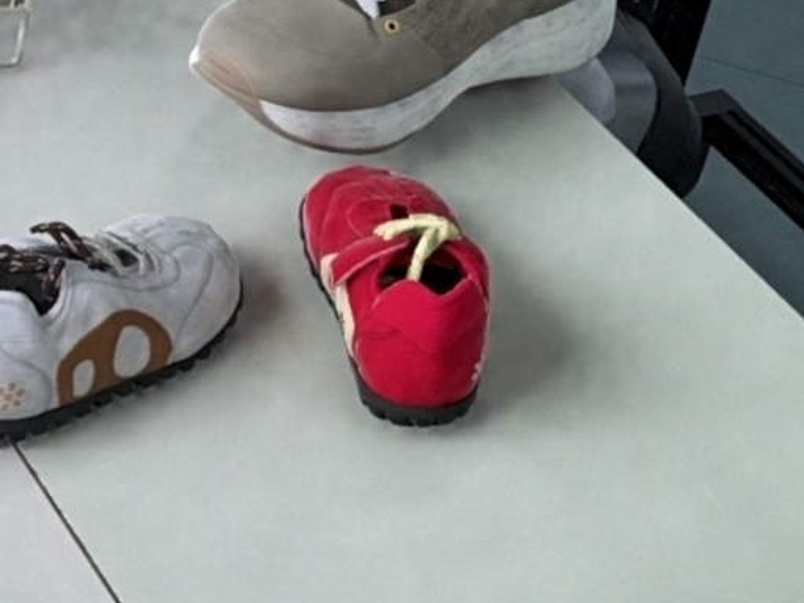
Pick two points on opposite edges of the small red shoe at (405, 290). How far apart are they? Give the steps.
Actual size ≈ 7.3 cm
Endpoints: (336, 318), (487, 259)
Apparent size = √((487 − 336)² + (318 − 259)²) = 162 px
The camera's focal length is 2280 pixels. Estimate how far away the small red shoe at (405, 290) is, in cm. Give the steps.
Depth = focal length × actual size ÷ apparent size = 2280 × 7.3 ÷ 162 = 102.7 cm
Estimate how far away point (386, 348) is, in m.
0.99
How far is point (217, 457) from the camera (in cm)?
97.0
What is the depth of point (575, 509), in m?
0.99
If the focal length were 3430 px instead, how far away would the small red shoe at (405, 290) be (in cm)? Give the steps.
Depth = focal length × actual size ÷ apparent size = 3430 × 7.3 ÷ 162 = 154.6 cm
